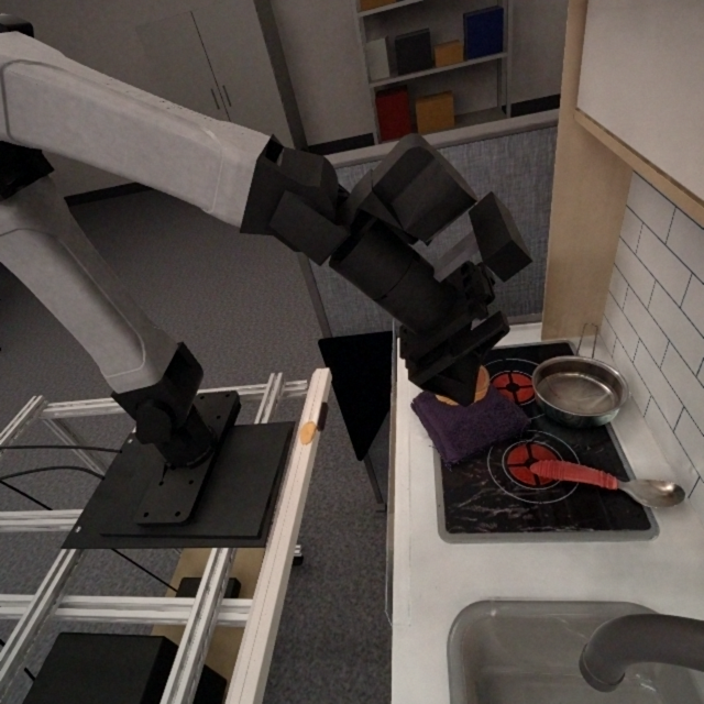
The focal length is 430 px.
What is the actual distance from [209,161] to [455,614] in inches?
16.17

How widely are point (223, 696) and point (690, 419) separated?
93.6cm

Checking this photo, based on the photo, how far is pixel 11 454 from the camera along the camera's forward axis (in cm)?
165.6

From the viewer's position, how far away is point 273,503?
1.599ft

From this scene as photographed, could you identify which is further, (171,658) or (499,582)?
(171,658)

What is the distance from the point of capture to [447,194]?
30.5 centimetres

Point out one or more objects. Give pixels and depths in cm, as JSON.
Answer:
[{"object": "purple towel", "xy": [458, 444], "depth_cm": 48.1}, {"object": "spoon", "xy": [653, 497], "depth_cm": 40.4}, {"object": "silver pot", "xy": [578, 378], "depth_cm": 53.1}]

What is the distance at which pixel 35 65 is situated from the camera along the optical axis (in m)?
0.269

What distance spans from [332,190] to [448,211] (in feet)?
0.286

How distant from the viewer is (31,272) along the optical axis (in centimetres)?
35.9

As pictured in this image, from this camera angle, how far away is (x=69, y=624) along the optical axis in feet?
3.609

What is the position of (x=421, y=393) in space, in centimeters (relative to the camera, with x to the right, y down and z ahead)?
(9.0, 5.3, 55.3)

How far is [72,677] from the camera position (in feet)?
2.206

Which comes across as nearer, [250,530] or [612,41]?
[612,41]

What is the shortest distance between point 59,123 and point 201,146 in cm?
9.3

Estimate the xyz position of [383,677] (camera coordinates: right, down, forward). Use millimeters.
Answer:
(64, 663, 878)

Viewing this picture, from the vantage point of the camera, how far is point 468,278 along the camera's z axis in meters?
0.387

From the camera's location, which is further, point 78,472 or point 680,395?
point 78,472
